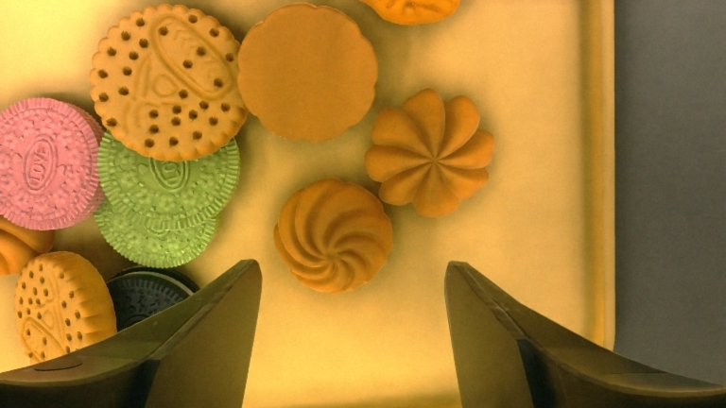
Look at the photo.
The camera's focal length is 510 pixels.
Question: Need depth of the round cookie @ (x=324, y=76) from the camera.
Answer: ~154 mm.

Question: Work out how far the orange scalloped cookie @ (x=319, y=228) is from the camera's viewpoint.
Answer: ~170 mm.

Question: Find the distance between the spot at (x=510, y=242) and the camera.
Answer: ~187 mm.

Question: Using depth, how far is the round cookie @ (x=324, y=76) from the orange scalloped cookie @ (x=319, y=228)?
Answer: ~49 mm.

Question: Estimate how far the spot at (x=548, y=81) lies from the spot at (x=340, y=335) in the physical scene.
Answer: ~121 mm.

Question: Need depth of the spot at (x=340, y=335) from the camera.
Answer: ~201 mm.

